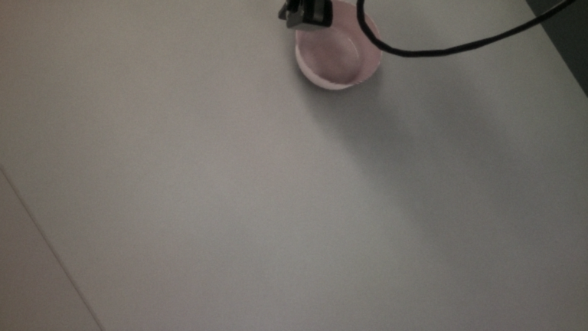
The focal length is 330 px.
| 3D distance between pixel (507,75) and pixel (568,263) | 311 mm. |
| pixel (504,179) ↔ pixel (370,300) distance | 285 mm. |
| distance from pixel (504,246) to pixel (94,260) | 551 mm. |
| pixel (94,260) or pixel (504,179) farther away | Pixel (504,179). |
